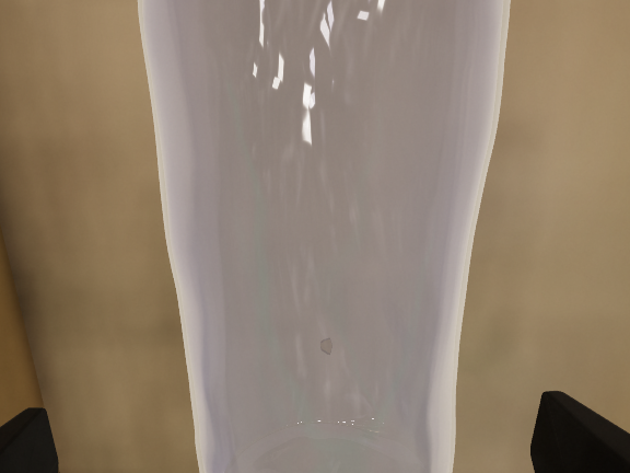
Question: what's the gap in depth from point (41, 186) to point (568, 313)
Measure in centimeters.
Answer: Point (568, 313) is more remote from the camera than point (41, 186) by 2.5 centimetres.

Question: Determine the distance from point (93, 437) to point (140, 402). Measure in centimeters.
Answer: The direct distance between point (93, 437) and point (140, 402) works out to 2.0 centimetres.

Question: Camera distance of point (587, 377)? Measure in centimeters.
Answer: The depth of point (587, 377) is 19.0 centimetres.

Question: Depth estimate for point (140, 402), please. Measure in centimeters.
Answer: The distance from the camera to point (140, 402) is 18.7 centimetres.

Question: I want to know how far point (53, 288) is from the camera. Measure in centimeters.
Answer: From the look of it, point (53, 288) is 16.8 centimetres from the camera.

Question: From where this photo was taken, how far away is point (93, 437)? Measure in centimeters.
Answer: Point (93, 437) appears at a camera distance of 19.3 centimetres.

